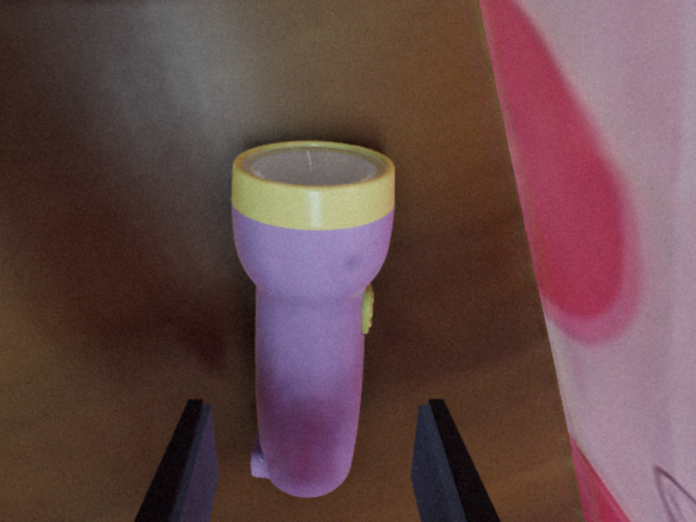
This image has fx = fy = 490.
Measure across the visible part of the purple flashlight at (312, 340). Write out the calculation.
Actual span ~ 11.9 cm
Endpoints: (312, 140), (312, 496)
Span in pixels = 496 - 140 = 356 px
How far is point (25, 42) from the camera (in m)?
0.130
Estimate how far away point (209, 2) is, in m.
0.134
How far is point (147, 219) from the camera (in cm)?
15.6
